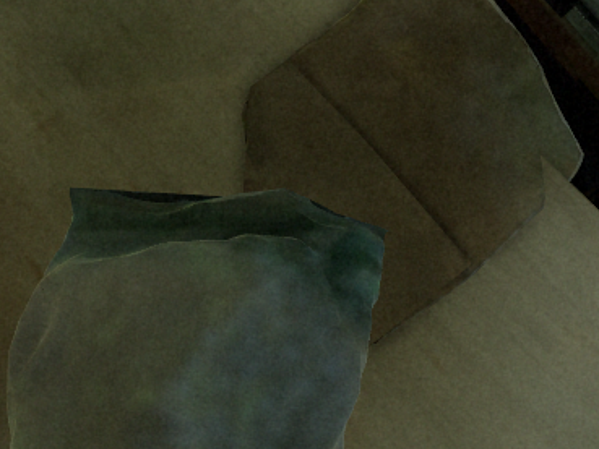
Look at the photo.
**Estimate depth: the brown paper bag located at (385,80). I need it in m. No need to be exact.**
~0.35 metres

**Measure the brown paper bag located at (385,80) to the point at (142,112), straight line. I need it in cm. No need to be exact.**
~15 centimetres

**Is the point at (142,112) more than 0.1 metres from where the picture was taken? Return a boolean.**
true

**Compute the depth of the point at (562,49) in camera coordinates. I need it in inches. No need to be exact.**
~21 inches

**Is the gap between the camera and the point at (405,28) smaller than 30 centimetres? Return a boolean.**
false

